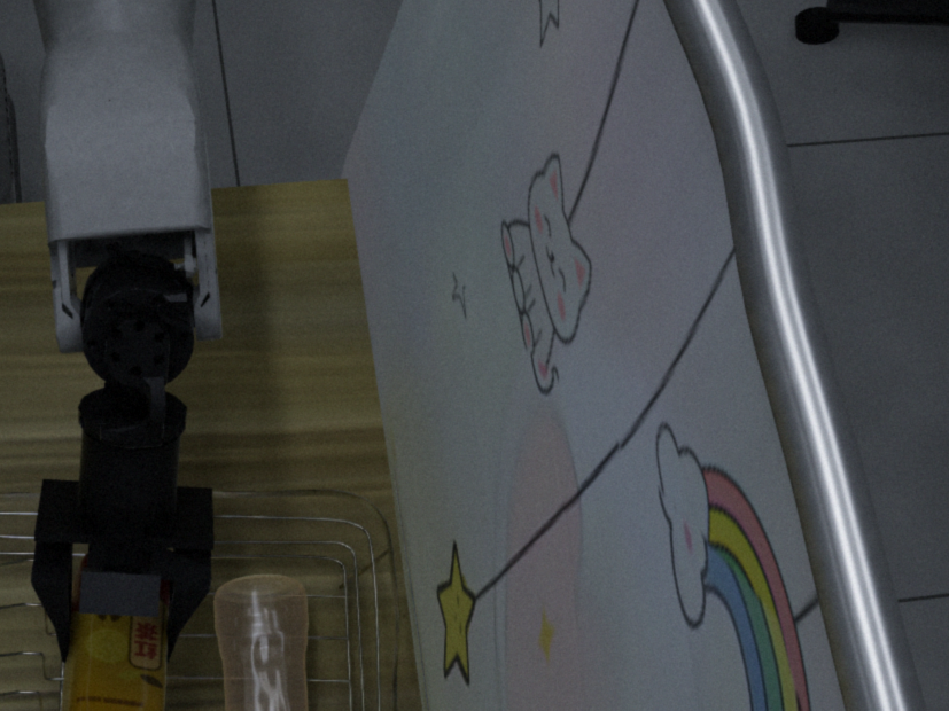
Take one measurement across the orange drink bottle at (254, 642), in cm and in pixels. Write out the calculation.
Actual size ≈ 5.8 cm
Edge pixels: (218, 642), (307, 642)
Size in the image = 307 − 218 = 89 px
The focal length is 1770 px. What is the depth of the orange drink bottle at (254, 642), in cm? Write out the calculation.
Depth = focal length × actual size ÷ size in the image = 1770 × 5.8 ÷ 89 = 115.3 cm
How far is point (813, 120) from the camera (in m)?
2.332
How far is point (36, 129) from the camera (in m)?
2.202
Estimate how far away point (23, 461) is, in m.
1.264
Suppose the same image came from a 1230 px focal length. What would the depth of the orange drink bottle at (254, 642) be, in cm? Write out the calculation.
Depth = focal length × actual size ÷ size in the image = 1230 × 5.8 ÷ 89 = 80.2 cm
